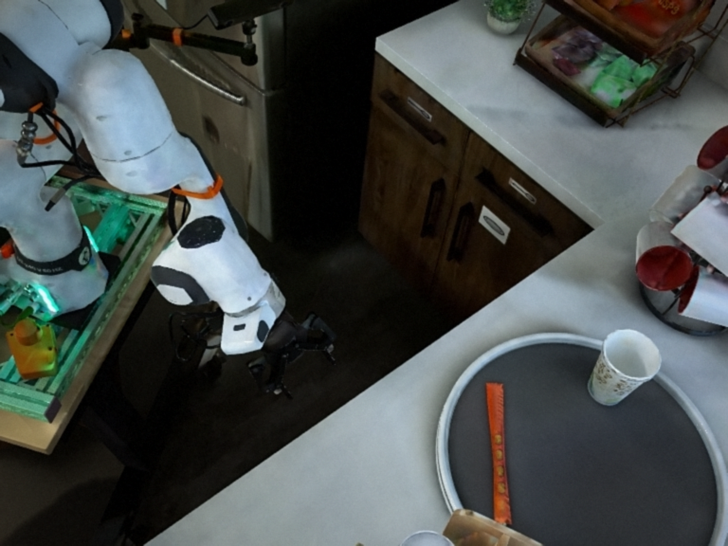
1. Distance of the snack rack at 584,22 from the lens?
5.2 ft
2. The small potted plant at 500,11 — depth?
5.8 ft
3. i need the depth for the cabinet door at 410,197
6.6 ft
